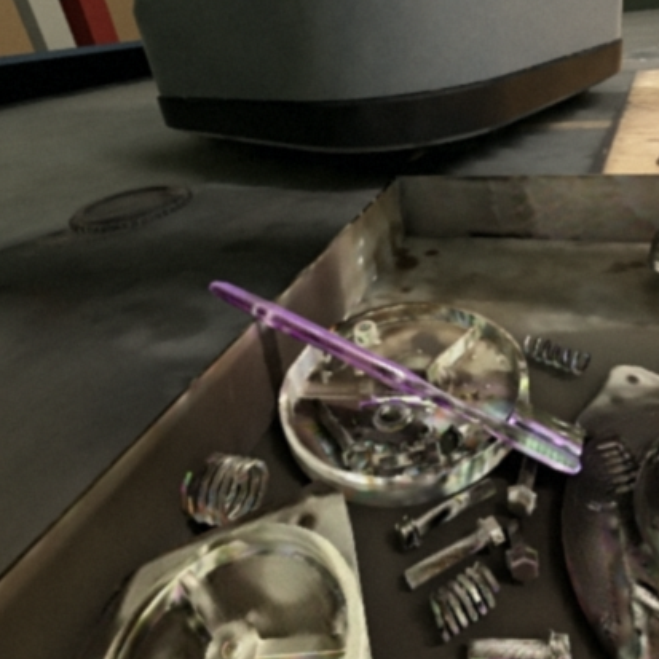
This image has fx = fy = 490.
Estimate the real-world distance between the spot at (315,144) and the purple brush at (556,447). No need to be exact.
I get 40 cm.
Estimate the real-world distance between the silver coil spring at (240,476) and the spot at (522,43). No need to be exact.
I get 48 cm.
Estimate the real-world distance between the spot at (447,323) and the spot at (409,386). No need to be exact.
I get 9 cm.
